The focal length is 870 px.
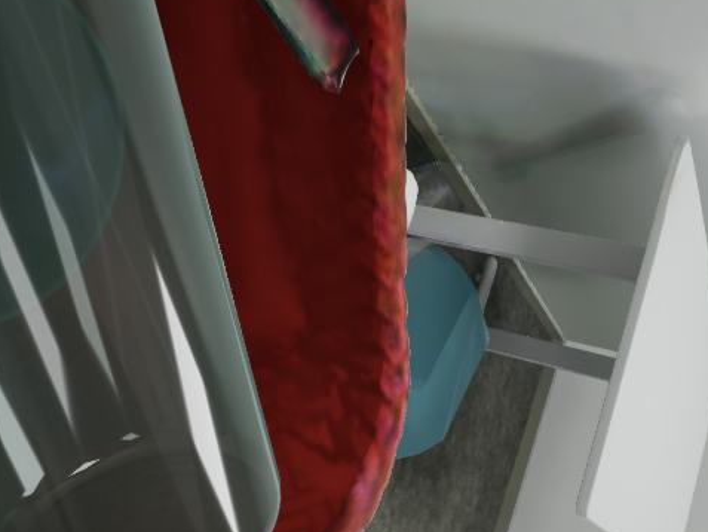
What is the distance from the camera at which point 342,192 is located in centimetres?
25.9

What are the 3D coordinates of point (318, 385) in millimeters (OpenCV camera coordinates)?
(-12, 39, 290)

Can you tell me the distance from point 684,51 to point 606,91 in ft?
0.753

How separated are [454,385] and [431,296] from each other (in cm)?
20.7

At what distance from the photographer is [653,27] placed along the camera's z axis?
1494 mm

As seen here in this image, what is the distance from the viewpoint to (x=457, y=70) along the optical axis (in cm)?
187.3

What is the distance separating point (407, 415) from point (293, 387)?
1552mm

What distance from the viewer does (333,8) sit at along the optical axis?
170 mm

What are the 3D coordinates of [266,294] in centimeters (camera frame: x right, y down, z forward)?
(-2.8, 0.9, 28.2)

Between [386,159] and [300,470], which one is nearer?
[386,159]

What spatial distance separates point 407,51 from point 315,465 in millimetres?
1678

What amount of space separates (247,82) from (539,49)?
5.026 ft

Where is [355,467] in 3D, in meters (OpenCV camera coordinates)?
(0.001, 0.065, 0.286)

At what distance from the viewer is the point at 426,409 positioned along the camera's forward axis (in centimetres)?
181.2

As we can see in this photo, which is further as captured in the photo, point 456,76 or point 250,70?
point 456,76

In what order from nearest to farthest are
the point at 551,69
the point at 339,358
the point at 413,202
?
the point at 339,358
the point at 413,202
the point at 551,69

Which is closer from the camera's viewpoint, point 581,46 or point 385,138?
point 385,138

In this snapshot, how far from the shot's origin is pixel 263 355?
0.292m

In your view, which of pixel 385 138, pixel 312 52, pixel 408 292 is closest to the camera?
pixel 312 52

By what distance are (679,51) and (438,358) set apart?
76.1cm

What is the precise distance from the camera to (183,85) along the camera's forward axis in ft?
0.851

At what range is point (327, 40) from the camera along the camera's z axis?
0.170 m

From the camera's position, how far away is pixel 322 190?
260mm
